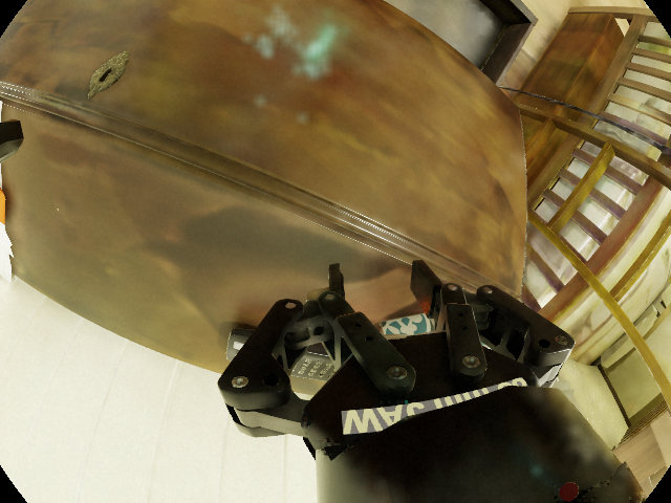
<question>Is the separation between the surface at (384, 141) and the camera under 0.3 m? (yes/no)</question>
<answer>yes</answer>
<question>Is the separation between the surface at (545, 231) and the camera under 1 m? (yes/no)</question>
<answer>yes</answer>
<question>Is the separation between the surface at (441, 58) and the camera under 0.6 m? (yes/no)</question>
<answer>yes</answer>
